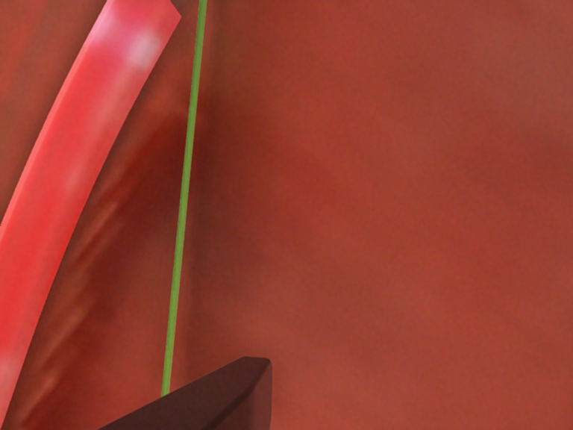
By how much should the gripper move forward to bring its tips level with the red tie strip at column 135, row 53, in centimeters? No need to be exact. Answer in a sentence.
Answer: Only counting the approach direction, the red tie strip at column 135, row 53 is forward of the fingertip plane by 3 centimeters.
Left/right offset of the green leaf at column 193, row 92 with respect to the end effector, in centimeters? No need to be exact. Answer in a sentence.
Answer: The TCP must translate sideways to align with the green leaf at column 193, row 92, by 4 centimeters to the left.
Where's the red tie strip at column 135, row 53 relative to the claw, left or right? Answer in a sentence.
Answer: Relative to the gripper, the red tie strip at column 135, row 53 is on the left.
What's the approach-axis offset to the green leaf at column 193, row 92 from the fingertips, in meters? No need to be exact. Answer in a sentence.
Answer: Looking down the gripper's axis, the fingertips are behind the green leaf at column 193, row 92 by 0.04 meters.
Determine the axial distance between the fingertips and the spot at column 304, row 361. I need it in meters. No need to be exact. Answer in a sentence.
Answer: The gripper's remaining advance to be level with the spot at column 304, row 361 is 0.03 meters.
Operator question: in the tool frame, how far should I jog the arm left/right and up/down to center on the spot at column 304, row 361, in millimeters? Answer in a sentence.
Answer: In the tool frame, pointing the fingers straight at the spot at column 304, row 361 calls for a shift of 22 millimeters to the left and 10 millimeters down.
